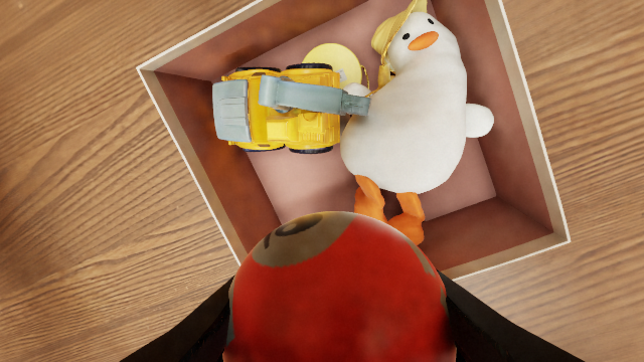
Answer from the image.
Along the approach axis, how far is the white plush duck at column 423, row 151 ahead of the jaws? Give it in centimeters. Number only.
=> 9.3
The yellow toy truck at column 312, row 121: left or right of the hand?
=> left
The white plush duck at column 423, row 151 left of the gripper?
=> nope
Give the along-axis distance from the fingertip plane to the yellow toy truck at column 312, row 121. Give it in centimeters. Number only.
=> 11.3
